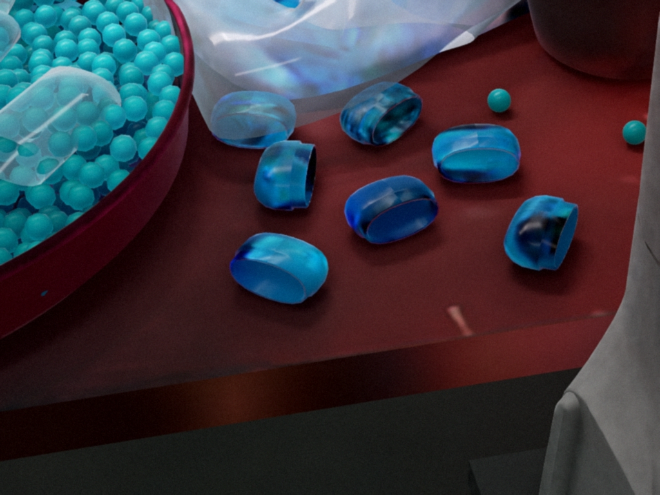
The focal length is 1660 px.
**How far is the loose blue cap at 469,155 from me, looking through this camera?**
~70.3 centimeters.

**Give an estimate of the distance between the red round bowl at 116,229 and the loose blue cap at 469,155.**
~16.4 centimeters.

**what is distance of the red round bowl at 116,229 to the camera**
~62.3 centimeters.

